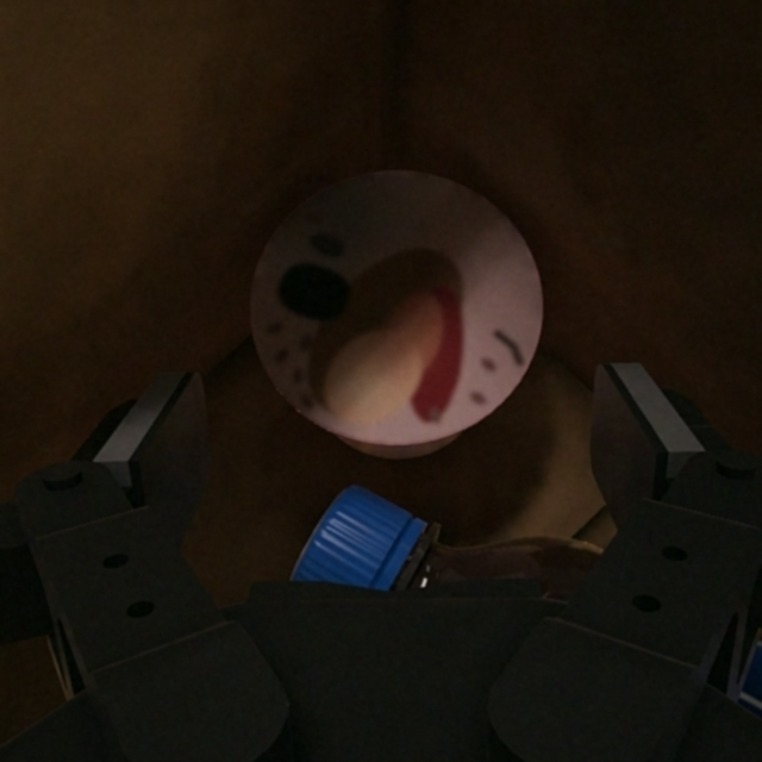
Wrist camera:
what sideways move puts the gripper in line with point (450, 299)? Roughly is fine. Reply in plain English.

Something like 1 cm right.

Estimate how much forward motion is left before the fingertips come level with the pink round container at (338, 288). Roughly is fine. Reply in plain English.

Estimated 3 cm.

Distance, please: fingertips to point (269, 383). Roughly is fine. Reply in plain English.

Around 8 cm, I'd say.

gripper to the pink round container at (338, 288): go left or go right? Reply in plain English.

Left, I think.

Depth to point (316, 362), please. Roughly is fine. Reply in plain English.

Roughly 17 cm from the viewpoint.

